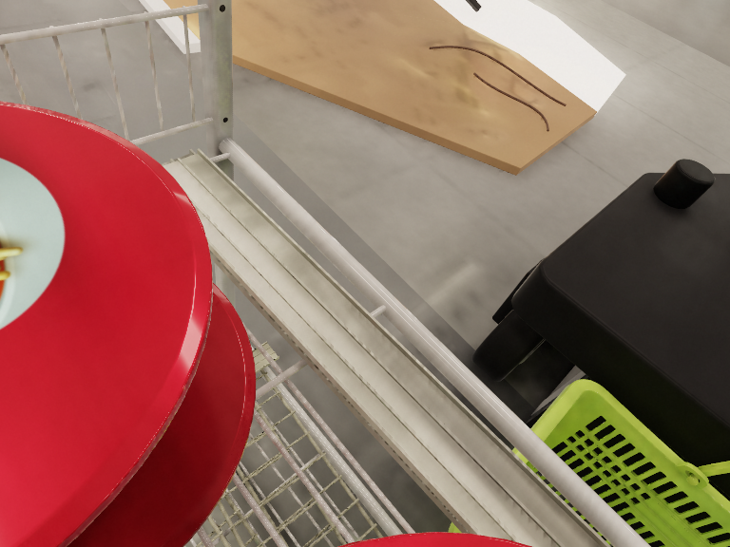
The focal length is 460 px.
- distance camera to the green basket at [582, 394]: 20.1 in.
- depth of the snack rack at [220, 133]: 12.8 in.
- camera range to point [457, 157]: 41.4 in.
- point [192, 208] depth (from camera): 4.5 in.
- point [238, 367] depth from viewpoint: 6.3 in.
- point [594, 36] z-depth: 67.1 in.
